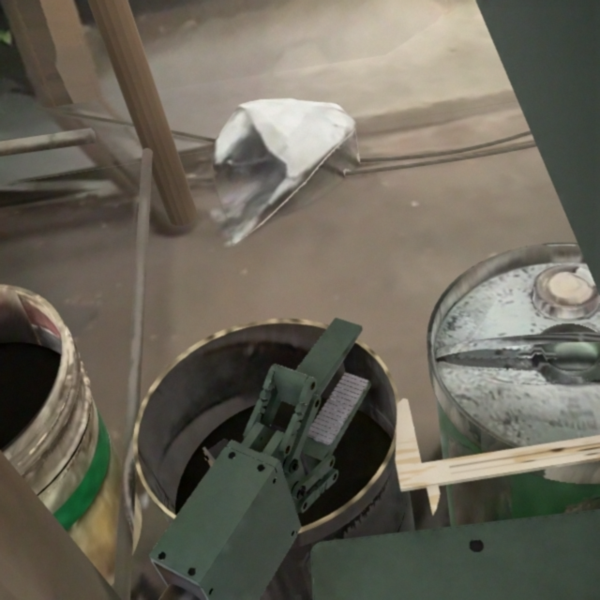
How far from the cable at (525, 133) is the white crumpled bag at (259, 137) (cm)? Format: JSON
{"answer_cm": 52.9}
Distance of the white crumpled bag at (259, 137) from the lens (cm)? Format: JSON
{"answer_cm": 152.7}
State how much farther from the camera the cable at (525, 133) is than pixel (563, 5). Report lengths in cm. Format: JSON
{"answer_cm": 148.0}
